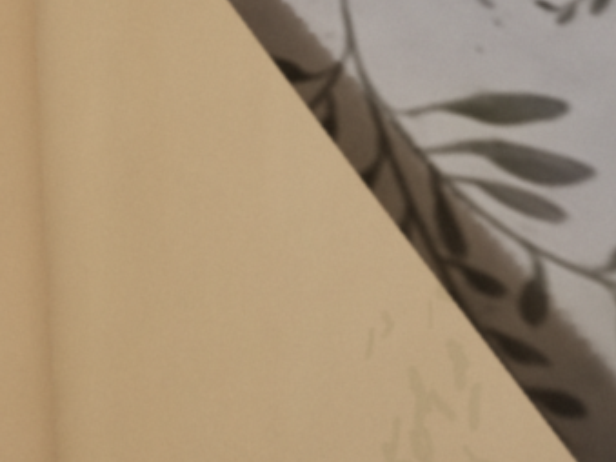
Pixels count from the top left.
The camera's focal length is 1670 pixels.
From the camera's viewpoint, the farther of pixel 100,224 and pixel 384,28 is pixel 384,28.
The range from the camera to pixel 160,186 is 16.3 cm.
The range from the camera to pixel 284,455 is 13.8 cm.
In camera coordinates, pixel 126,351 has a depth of 15.8 cm.
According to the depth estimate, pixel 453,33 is 19.7 cm from the camera.
